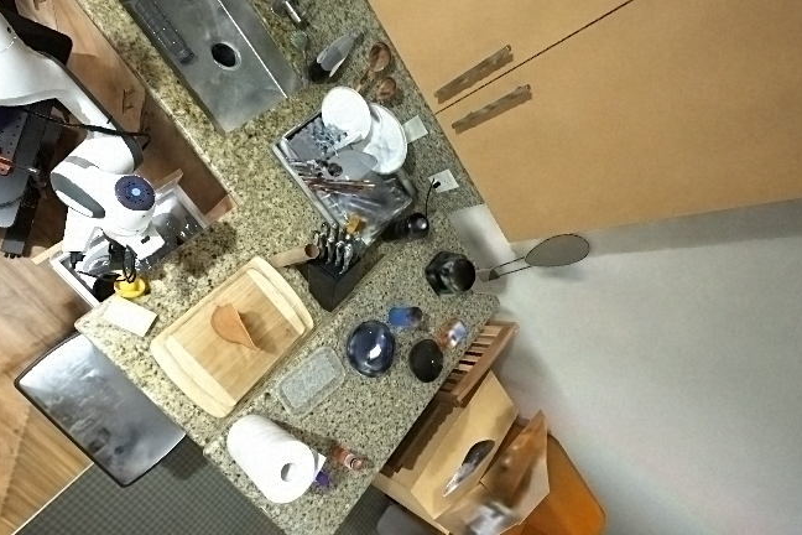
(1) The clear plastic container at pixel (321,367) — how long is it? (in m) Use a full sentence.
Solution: From one end to the other, the clear plastic container at pixel (321,367) is roughly 0.221 m.
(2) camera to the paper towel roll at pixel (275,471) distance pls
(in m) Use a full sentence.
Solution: From the lens, the paper towel roll at pixel (275,471) is about 0.913 m away.
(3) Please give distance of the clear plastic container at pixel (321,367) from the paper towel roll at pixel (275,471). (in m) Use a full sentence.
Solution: Measured in 3D, the distance from the clear plastic container at pixel (321,367) to the paper towel roll at pixel (275,471) is 0.416 m.
